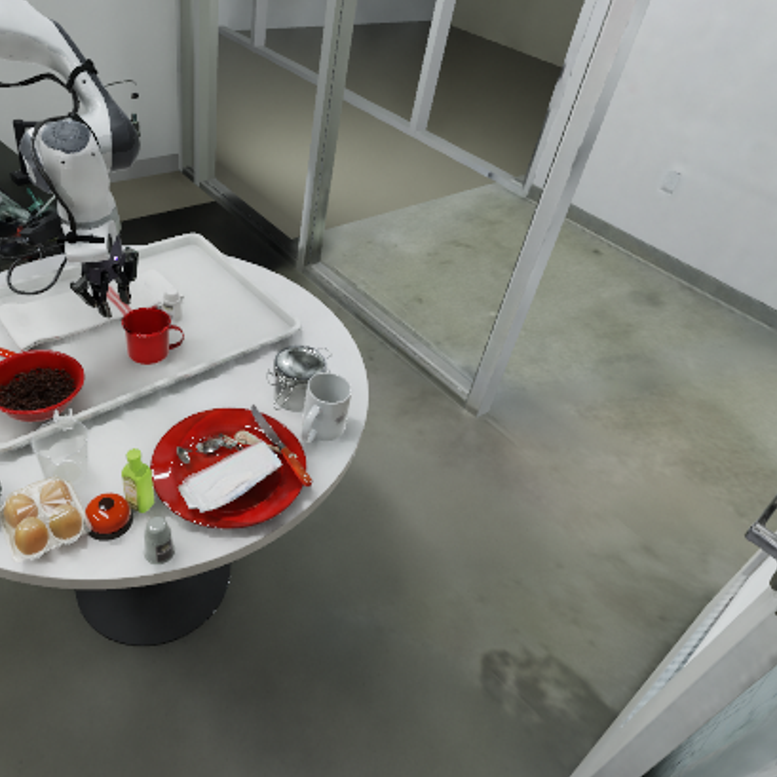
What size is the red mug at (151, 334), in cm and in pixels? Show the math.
Actual span ≈ 10.9 cm
Opposite edges: (125, 340), (182, 328)
Span in the image = √((182 - 125)² + (340 - 328)²) = 58 px
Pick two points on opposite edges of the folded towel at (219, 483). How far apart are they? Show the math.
Actual span ≈ 16.1 cm
Opposite edges: (186, 501), (275, 454)
Span in the image = √((275 - 186)² + (501 - 454)²) = 101 px
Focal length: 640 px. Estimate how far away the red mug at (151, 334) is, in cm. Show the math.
Distance = focal length × actual span / span in the image = 640 × 10.9 / 58 = 120.3 cm
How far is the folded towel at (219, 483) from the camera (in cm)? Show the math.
Distance = focal length × actual span / span in the image = 640 × 16.1 / 101 = 102.0 cm
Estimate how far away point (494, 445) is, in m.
2.245
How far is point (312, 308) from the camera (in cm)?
148.7
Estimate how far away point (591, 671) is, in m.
1.656
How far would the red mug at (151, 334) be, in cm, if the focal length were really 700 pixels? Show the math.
Distance = focal length × actual span / span in the image = 700 × 10.9 / 58 = 131.6 cm
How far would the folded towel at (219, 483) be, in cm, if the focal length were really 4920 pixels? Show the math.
Distance = focal length × actual span / span in the image = 4920 × 16.1 / 101 = 784.3 cm
